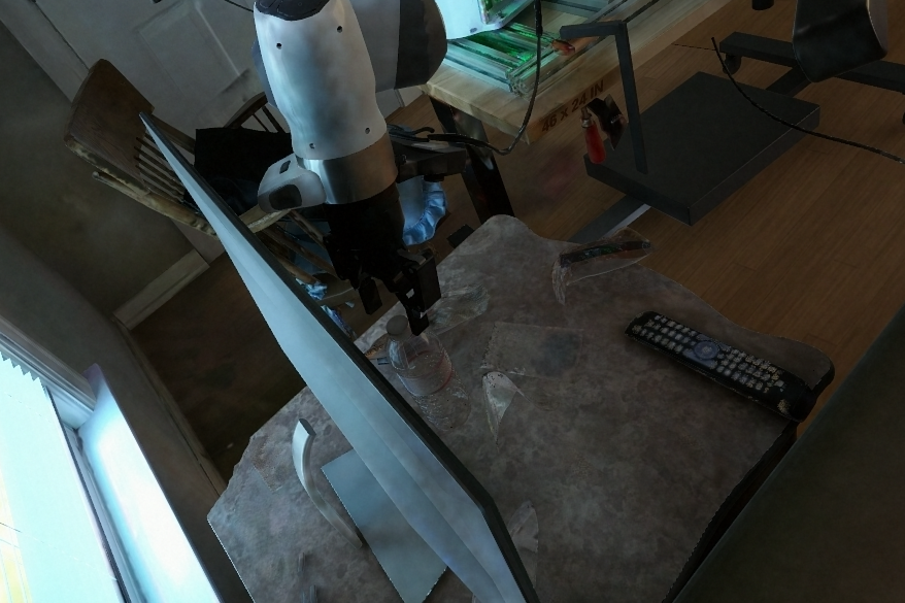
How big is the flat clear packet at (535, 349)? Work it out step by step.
Real span ≈ 13.1 cm
Opposite edges: (486, 342), (580, 356)
Apparent span = √((580 - 486)² + (356 - 342)²) = 95 px
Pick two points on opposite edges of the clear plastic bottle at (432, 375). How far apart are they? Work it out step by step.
Real span ≈ 6.4 cm
Opposite edges: (407, 390), (453, 364)
Apparent span = √((453 - 407)² + (390 - 364)²) = 53 px
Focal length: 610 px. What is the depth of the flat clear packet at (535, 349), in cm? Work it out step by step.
Depth = focal length · real span / apparent span = 610 · 13.1 / 95 = 84.1 cm
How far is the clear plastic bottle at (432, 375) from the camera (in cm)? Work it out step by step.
Depth = focal length · real span / apparent span = 610 · 6.4 / 53 = 73.7 cm
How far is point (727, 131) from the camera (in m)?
1.53
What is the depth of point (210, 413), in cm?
175.4
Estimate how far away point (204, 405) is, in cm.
178.6
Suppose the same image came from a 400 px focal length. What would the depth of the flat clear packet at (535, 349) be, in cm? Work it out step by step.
Depth = focal length · real span / apparent span = 400 · 13.1 / 95 = 55.2 cm
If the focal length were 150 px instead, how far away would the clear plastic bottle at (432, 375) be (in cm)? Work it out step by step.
Depth = focal length · real span / apparent span = 150 · 6.4 / 53 = 18.1 cm
